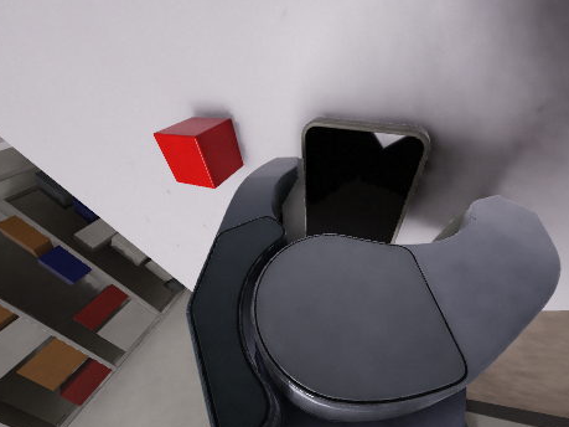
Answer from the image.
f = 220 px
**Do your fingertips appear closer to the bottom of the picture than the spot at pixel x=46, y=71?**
yep

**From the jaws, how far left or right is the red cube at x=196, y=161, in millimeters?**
left: 89 millimeters

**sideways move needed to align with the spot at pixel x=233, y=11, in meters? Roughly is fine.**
left: 0.05 meters

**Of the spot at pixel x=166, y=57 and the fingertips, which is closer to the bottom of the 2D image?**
the fingertips

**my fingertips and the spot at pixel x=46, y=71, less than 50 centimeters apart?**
yep

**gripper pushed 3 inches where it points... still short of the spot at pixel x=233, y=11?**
nope

